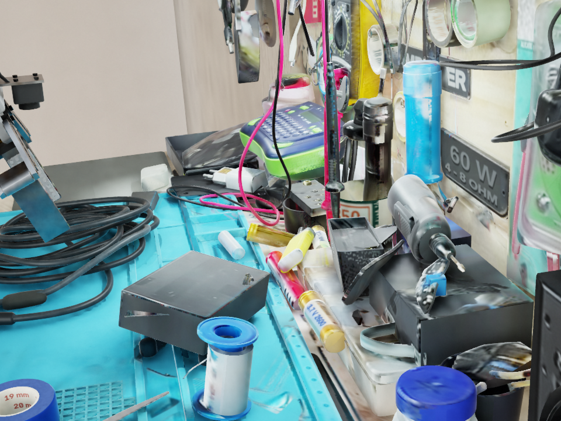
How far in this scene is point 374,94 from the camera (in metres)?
0.789

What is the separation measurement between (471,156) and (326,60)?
13.4cm

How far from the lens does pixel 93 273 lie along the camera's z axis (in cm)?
74.1

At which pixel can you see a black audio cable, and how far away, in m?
(91, 215), 0.855 m

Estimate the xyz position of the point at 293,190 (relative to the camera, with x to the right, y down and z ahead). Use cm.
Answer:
(1.3, -2.0, 80.9)

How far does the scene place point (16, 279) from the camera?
733 mm

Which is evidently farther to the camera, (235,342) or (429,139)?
(429,139)

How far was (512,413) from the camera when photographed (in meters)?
0.466

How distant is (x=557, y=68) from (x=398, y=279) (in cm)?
17.6

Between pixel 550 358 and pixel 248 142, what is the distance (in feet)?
1.412

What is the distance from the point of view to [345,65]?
2.591 feet

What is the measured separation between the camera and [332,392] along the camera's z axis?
1.799ft

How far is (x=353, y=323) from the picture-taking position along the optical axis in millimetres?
573

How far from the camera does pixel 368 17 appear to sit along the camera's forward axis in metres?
0.760

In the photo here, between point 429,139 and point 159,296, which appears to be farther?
point 429,139

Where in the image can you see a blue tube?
[419, 106]

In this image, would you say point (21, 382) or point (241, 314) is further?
point (241, 314)

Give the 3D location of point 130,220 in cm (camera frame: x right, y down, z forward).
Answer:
(-15.2, 1.0, 79.9)

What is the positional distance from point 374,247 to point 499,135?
7.34 inches
